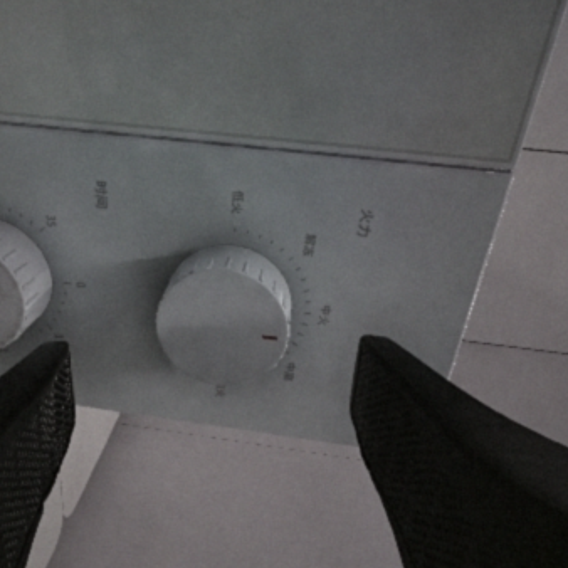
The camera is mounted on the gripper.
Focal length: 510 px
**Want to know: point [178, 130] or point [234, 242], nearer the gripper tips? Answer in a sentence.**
Go with point [234, 242].

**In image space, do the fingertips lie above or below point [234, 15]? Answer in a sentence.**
In the image, the fingertips are below point [234, 15].

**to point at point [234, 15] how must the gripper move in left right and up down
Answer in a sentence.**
Move 5 mm right and 79 mm up.

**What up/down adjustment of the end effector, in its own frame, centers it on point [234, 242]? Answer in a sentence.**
Go 20 mm up.

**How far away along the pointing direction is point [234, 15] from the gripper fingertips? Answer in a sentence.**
That'd be 37 mm.

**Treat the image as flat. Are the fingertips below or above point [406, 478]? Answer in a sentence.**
The fingertips appear above point [406, 478] in the image.

